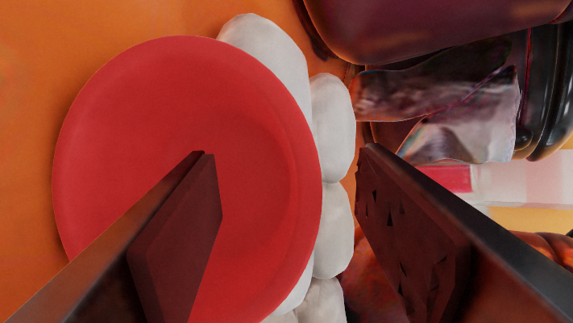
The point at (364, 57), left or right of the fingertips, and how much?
My estimate is 83 mm to the right.

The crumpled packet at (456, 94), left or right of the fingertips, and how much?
My estimate is 180 mm to the right.

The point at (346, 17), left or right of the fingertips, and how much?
My estimate is 52 mm to the right.

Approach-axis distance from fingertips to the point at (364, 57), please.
About 212 mm.

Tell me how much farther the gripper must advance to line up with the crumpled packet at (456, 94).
Roughly 213 mm ahead of the tips.

